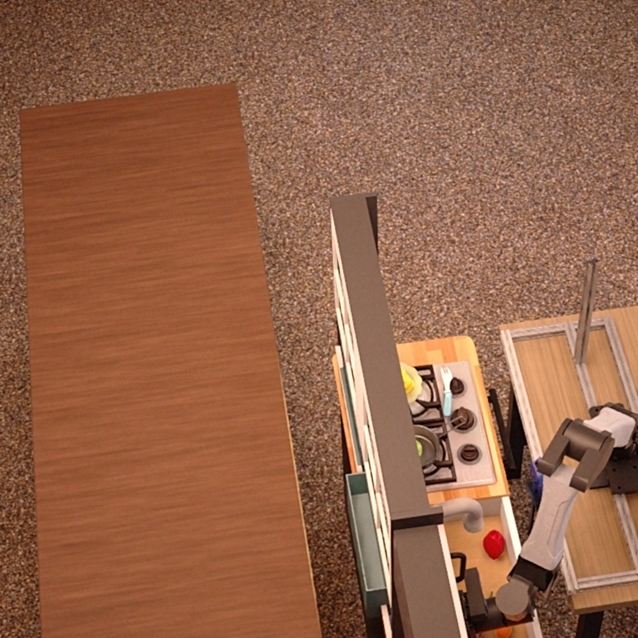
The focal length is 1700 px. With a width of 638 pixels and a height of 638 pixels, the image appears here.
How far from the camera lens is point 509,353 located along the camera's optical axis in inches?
134.52

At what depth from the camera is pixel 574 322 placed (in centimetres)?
345.7

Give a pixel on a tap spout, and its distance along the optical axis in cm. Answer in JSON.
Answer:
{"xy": [473, 517], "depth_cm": 298.4}

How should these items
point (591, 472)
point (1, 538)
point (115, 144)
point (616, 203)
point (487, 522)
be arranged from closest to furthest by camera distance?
point (591, 472) < point (487, 522) < point (115, 144) < point (1, 538) < point (616, 203)

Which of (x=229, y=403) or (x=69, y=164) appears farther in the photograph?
(x=69, y=164)

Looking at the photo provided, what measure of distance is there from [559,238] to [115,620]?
1.883 m

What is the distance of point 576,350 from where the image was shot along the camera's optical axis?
336.1 cm

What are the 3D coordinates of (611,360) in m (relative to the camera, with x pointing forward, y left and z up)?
(3.422, -0.590, -0.083)

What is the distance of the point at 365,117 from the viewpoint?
15.092 feet

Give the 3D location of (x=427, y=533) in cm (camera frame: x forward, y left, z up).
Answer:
(262.5, -16.8, -33.2)

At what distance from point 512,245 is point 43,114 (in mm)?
1314

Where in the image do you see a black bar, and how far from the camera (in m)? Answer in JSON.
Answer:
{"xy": [490, 398], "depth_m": 3.423}

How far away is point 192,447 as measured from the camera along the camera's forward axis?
3.057 meters

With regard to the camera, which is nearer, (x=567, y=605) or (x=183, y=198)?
(x=183, y=198)

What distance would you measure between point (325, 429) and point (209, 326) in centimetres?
82.7

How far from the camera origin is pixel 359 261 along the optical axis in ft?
9.590

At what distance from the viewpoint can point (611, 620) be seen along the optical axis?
365.0 cm

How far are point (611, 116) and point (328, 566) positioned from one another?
1.561m

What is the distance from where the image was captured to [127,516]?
297.4cm
